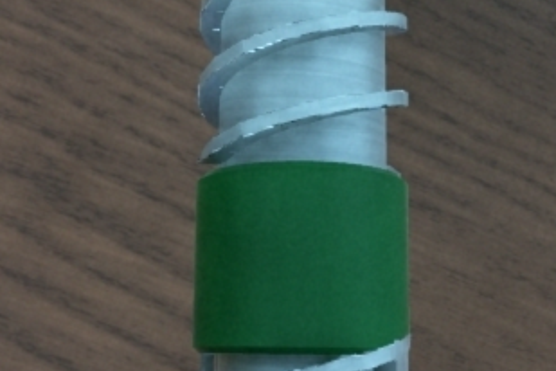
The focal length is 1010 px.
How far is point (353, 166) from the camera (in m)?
0.087
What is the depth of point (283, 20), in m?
0.091
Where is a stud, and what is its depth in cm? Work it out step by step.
Position in the image: (321, 307)
Edge pixels: (201, 178), (401, 178)
Apparent size = 401 - 201 = 200 px
Real size ≈ 1.8 cm
Depth = focal length * real size / apparent size = 1010 * 1.8 / 200 = 9.1 cm
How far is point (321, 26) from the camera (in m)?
0.088
